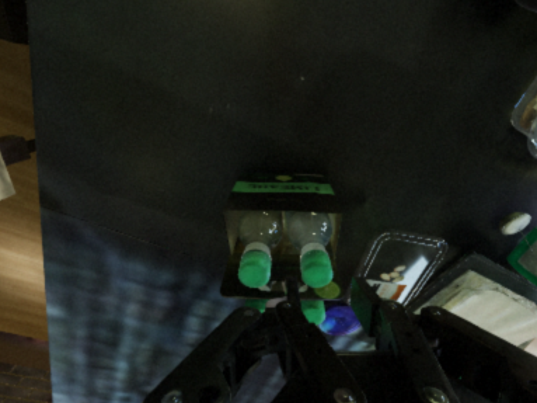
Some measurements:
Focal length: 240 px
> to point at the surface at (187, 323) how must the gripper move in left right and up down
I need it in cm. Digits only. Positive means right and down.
[-21.7, 20.6]
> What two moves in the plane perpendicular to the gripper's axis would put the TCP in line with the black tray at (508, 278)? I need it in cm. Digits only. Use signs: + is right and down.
[33.3, 8.2]
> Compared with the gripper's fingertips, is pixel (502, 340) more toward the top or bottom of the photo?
bottom
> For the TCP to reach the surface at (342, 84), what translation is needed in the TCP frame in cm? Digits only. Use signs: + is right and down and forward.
[4.1, -17.3, 14.0]
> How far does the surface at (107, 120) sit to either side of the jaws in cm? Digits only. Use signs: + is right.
-22.5
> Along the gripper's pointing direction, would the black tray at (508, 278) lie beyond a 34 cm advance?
nope
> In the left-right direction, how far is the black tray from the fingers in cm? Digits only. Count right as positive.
33.3
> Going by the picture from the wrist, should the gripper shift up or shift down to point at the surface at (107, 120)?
up
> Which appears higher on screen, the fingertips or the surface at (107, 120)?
the surface at (107, 120)
